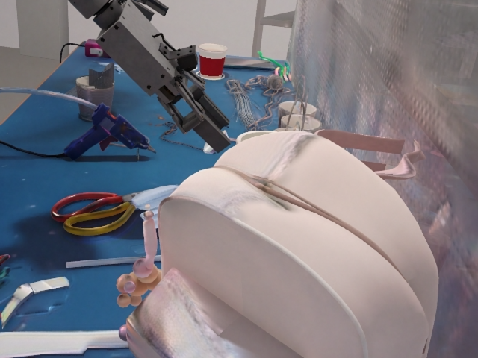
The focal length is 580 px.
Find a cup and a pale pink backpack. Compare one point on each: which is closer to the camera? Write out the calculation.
Cup: pixel (212, 70), depth ≈ 142.3 cm
Pale pink backpack: pixel (264, 237), depth ≈ 37.9 cm
Compare the depths: 37.9 < 142.3
Closer to the camera: pale pink backpack
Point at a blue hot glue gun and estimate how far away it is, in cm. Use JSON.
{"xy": [131, 136], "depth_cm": 95.6}
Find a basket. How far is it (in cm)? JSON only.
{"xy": [283, 130], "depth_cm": 99.2}
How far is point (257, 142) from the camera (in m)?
0.471
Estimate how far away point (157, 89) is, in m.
0.715
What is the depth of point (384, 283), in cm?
38.3
